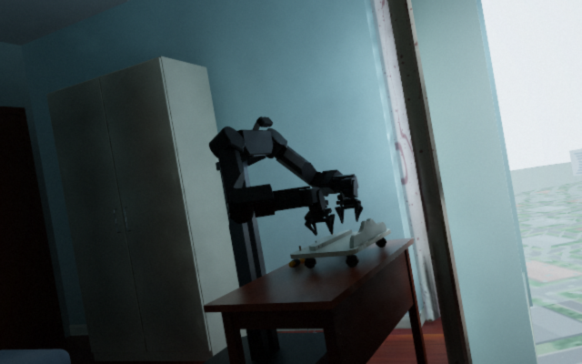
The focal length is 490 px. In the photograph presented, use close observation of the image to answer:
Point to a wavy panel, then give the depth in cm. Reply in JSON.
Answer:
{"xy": [322, 242], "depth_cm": 205.8}

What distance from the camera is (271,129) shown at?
8.076 feet

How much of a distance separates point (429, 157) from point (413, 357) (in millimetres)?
1305

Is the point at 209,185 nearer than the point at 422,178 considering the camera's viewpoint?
No

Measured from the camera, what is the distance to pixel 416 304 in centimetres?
230.0

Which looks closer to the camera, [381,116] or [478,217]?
[478,217]

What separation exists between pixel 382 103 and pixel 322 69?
0.468 meters

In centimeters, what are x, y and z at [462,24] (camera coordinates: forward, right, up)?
(191.4, 67.6, 62.2)

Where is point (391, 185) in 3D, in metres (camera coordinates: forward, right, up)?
(3.100, 0.641, -0.020)

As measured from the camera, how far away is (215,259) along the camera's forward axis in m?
3.320

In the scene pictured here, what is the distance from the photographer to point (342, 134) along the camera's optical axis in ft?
10.536

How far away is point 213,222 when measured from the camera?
11.020 ft

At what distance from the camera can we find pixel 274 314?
63.32 inches

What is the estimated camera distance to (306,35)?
10.712ft

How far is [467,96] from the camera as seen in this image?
6.319ft

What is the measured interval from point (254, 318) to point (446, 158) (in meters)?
0.995

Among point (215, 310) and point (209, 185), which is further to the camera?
point (209, 185)

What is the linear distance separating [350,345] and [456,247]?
26.35 inches
